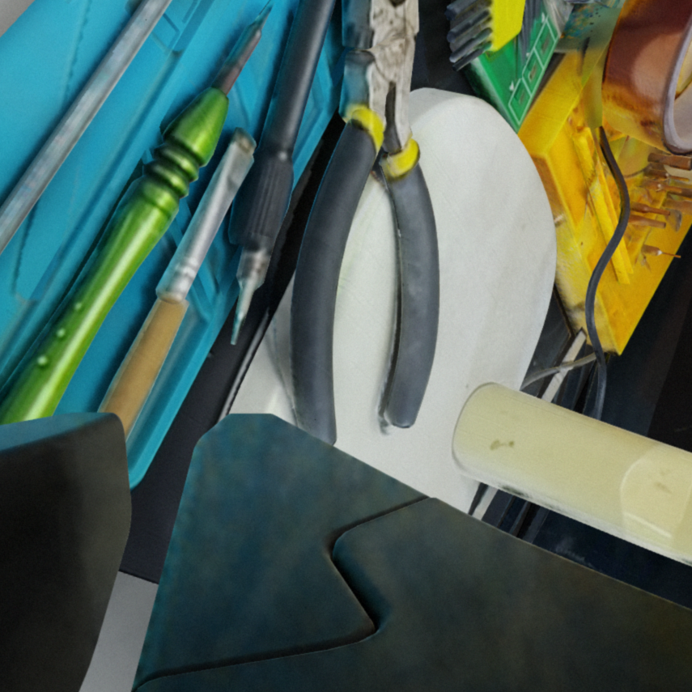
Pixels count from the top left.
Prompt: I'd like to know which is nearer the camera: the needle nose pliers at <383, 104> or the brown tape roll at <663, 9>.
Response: the needle nose pliers

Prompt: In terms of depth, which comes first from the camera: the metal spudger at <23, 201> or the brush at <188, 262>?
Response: the metal spudger

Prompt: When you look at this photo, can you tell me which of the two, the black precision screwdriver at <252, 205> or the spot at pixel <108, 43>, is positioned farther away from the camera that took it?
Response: the black precision screwdriver at <252, 205>

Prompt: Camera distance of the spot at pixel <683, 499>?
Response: approximately 268 millimeters

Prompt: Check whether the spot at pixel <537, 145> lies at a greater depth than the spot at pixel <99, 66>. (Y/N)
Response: Y

